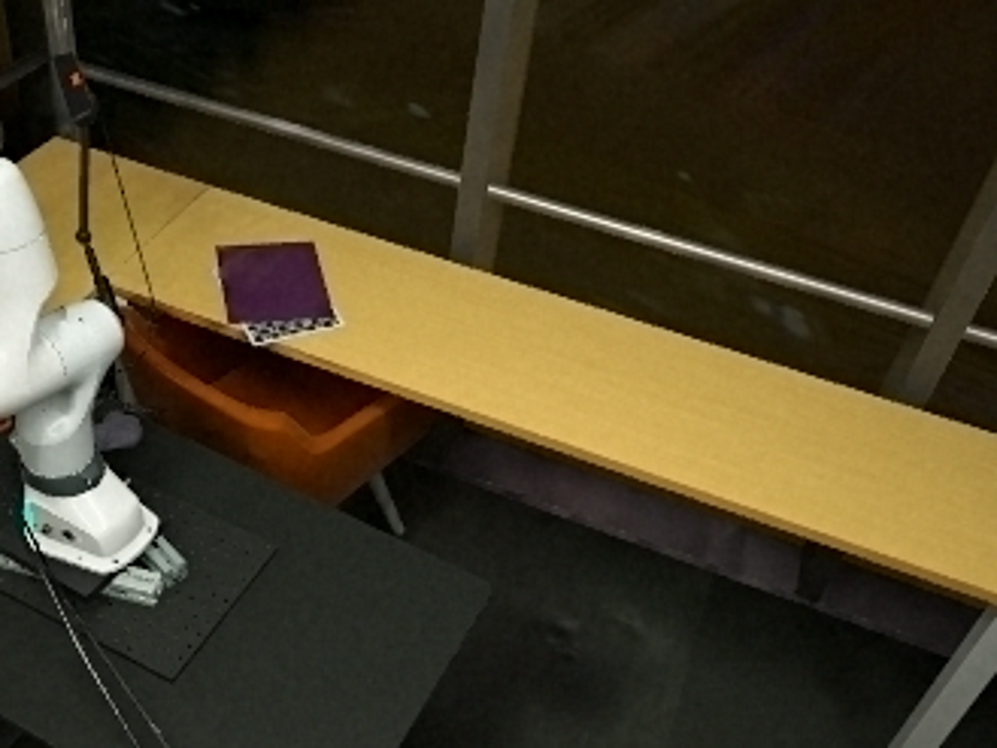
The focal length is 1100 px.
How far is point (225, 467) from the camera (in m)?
2.032
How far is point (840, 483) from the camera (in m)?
2.173
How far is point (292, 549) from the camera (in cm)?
190.7
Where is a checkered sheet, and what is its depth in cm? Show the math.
Location: (271, 334)
Edges: (248, 334), (342, 320)
Size in pixels = √((342 - 248)² + (334 - 320)²) = 95 px
Real size ≈ 20.5 cm
Distance from the camera = focal length × real size / size in pixels = 1100 × 20.5 / 95 = 237.4 cm
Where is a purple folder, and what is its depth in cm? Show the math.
Location: (289, 274)
Edges: (221, 285), (323, 278)
Size in pixels = √((323 - 221)² + (285 - 278)²) = 102 px
Real size ≈ 22.8 cm
Distance from the camera = focal length × real size / size in pixels = 1100 × 22.8 / 102 = 245.9 cm
